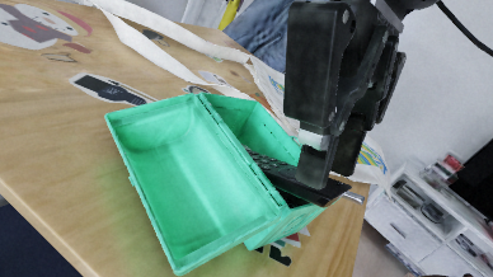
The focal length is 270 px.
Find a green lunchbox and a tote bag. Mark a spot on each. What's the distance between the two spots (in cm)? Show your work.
Green lunchbox: at (197, 162), depth: about 23.7 cm
Tote bag: at (126, 36), depth: about 37.4 cm
Gap across the image: about 21.6 cm
Depth gap = 37.4 - 23.7 = 13.7 cm
Straight-line distance = sqrt(gap across the image^2 + depth gap^2) = sqrt(21.6^2 + 13.7^2) = 25.6 cm
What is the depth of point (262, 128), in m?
0.30
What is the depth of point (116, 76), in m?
0.31
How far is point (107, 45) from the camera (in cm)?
35.1
